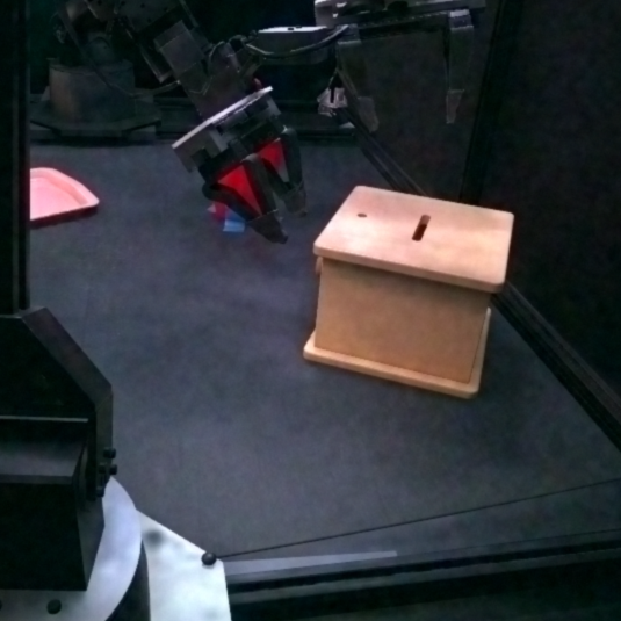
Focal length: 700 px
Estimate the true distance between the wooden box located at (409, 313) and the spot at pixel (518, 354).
14.3cm

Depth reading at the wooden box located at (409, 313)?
56.1cm

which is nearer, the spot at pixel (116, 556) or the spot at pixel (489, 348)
the spot at pixel (116, 556)

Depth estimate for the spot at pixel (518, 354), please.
64.2cm

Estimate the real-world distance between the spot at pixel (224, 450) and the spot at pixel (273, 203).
21.1cm

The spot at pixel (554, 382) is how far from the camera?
60.8cm

